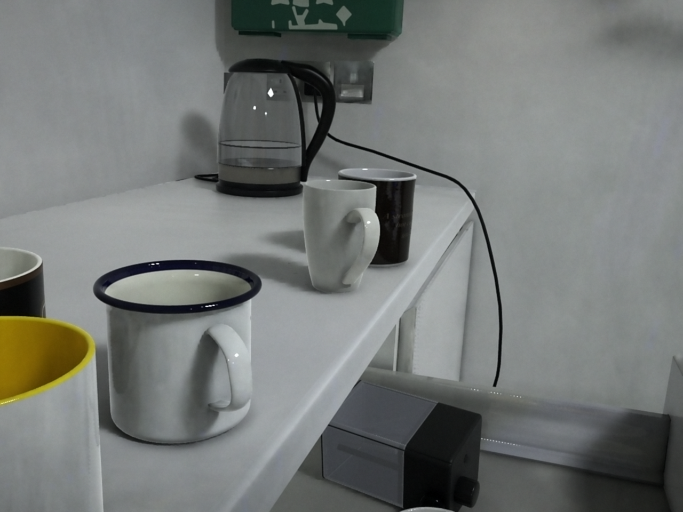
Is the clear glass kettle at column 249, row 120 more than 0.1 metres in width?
yes

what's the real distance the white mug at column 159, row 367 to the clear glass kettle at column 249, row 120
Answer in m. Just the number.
0.83

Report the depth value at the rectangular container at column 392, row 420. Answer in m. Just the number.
0.63

